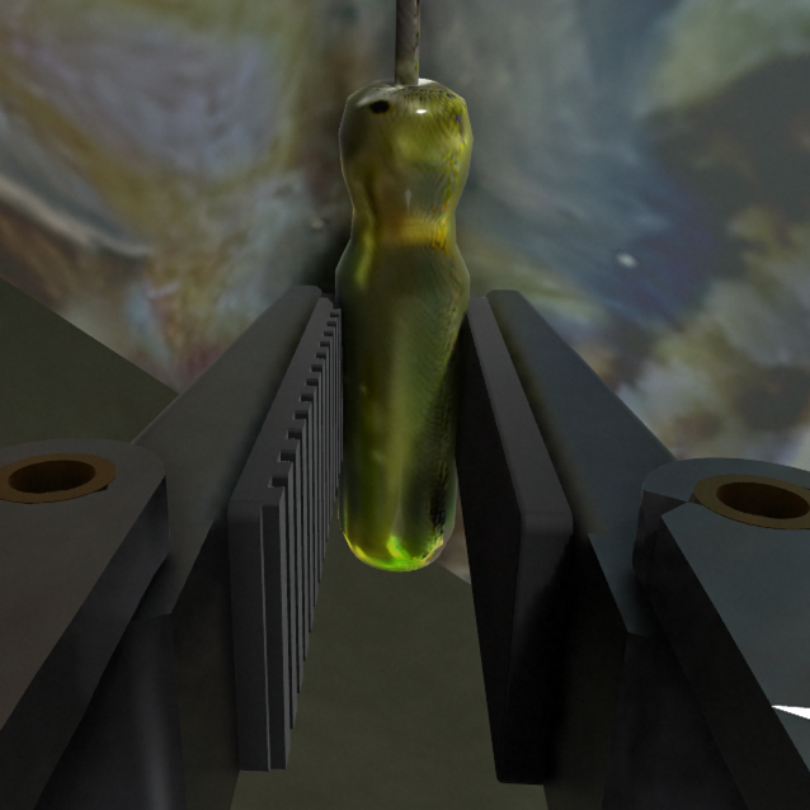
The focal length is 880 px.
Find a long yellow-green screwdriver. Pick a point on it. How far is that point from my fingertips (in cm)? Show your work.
Where the fingertips would meet: at (401, 377), depth ≈ 11.1 cm
Long yellow-green screwdriver: at (411, 526), depth ≈ 11.6 cm
Forward = object depth - fingertip depth = 11.6 - 11.1 = 0.5 cm
Right of the fingertips ≈ 0.2 cm
Down from the fingertips ≈ 1.9 cm
Distance = √(forward² + right² + down²) = √(0.5² + 0.2² + 1.9²) = 2.0 cm
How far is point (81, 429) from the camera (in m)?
1.131
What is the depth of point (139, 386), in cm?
107.0
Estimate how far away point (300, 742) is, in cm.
147.4
